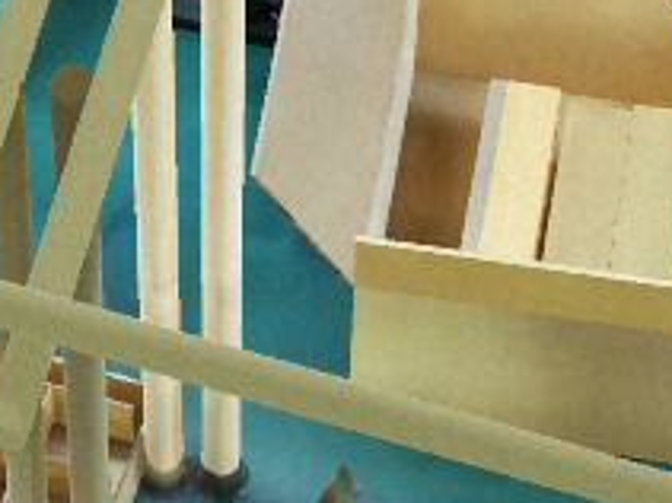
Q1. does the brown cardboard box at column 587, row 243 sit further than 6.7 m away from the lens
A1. no

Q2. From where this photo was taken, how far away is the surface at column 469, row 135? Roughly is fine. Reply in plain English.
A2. The image puts the surface at column 469, row 135 at a depth of 4.1 m.

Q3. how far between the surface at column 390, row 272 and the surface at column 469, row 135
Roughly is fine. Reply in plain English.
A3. A straight line from the surface at column 390, row 272 to the surface at column 469, row 135 would be 0.4 m long.

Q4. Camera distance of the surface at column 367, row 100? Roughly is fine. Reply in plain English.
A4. The surface at column 367, row 100 appears at a camera distance of 3.8 m.

